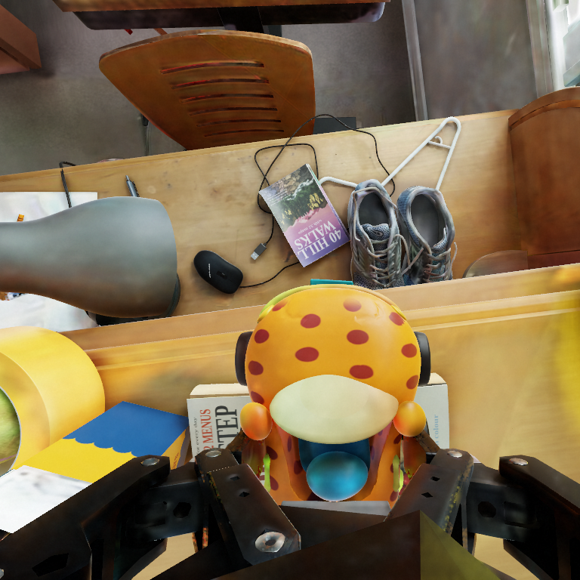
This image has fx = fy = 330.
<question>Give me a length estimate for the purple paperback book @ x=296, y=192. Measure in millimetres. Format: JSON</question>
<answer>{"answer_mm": 168}</answer>
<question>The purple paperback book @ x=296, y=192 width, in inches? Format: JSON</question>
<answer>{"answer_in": 4.3}</answer>
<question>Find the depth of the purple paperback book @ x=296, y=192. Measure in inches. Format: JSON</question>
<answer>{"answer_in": 24.6}</answer>
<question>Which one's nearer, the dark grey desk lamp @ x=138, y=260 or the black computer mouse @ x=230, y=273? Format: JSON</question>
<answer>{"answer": "dark grey desk lamp"}</answer>
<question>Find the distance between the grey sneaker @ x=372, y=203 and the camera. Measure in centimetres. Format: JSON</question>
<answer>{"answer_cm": 62.2}</answer>
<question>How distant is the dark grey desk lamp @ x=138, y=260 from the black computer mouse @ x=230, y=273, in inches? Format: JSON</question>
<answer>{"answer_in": 13.5}</answer>
